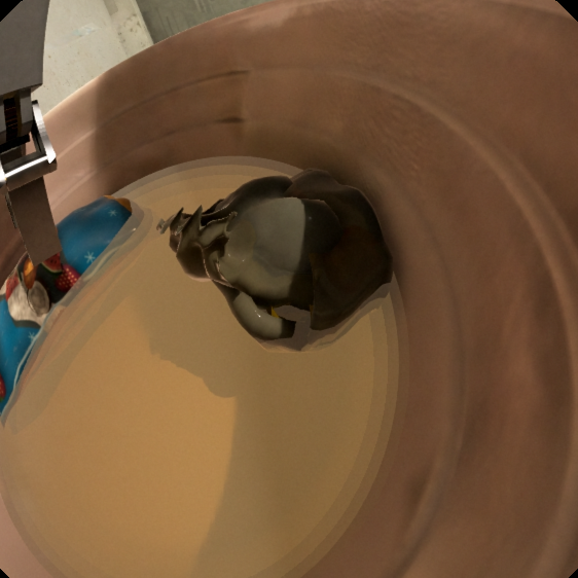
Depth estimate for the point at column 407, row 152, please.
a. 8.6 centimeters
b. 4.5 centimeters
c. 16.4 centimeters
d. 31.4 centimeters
a
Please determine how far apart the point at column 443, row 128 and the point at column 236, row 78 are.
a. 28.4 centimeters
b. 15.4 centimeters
b
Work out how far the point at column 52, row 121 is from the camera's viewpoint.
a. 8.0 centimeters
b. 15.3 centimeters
b
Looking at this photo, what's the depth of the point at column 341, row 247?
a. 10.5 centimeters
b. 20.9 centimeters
a
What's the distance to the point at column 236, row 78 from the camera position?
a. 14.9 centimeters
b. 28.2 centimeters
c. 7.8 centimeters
a
